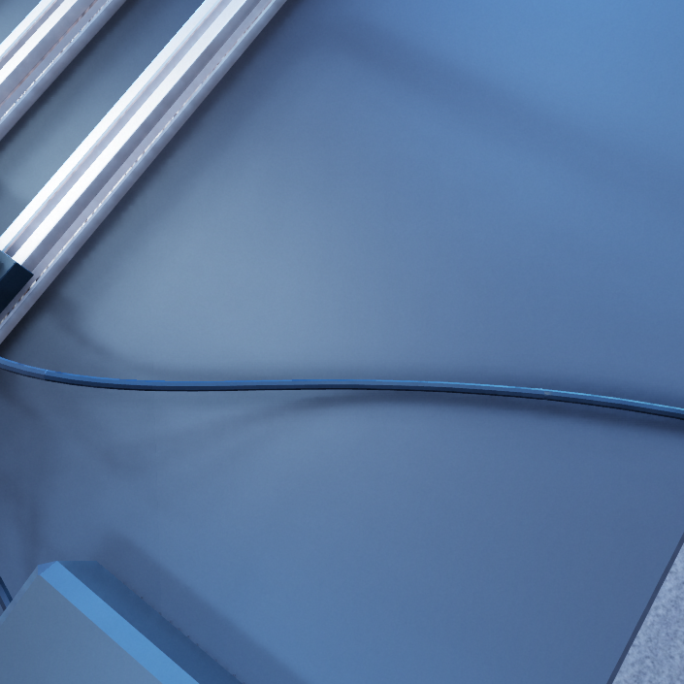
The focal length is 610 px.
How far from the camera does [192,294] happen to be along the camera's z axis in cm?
27.0

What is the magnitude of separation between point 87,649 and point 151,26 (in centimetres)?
30.0

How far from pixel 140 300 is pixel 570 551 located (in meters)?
0.203

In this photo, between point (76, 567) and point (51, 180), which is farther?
point (51, 180)

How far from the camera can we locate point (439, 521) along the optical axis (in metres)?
0.222

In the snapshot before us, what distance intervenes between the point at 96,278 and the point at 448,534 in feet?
0.627

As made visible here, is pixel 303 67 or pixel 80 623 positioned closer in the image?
pixel 80 623

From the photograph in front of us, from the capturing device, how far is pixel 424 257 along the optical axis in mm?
258

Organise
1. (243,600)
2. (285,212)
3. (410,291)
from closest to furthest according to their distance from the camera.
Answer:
1. (243,600)
2. (410,291)
3. (285,212)

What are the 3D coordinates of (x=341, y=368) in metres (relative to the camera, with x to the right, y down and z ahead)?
(0.000, 0.011, 0.248)

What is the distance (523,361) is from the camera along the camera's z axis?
0.778 feet

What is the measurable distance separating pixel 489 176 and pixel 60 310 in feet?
0.662

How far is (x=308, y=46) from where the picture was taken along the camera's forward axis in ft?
1.008

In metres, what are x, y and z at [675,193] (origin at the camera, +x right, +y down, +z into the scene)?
(0.137, -0.061, 0.250)

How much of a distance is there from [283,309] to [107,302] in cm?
8.3

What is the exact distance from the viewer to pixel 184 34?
11.25 inches

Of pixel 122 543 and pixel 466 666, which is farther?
pixel 122 543

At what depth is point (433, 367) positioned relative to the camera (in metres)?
0.242

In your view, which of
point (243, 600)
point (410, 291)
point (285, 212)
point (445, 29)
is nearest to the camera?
point (243, 600)

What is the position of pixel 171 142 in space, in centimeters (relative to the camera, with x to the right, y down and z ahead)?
(-8.4, -9.8, 30.1)

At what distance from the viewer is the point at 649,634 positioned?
2.550 ft

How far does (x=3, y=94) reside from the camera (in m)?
0.301

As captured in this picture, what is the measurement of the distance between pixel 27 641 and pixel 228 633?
0.216ft
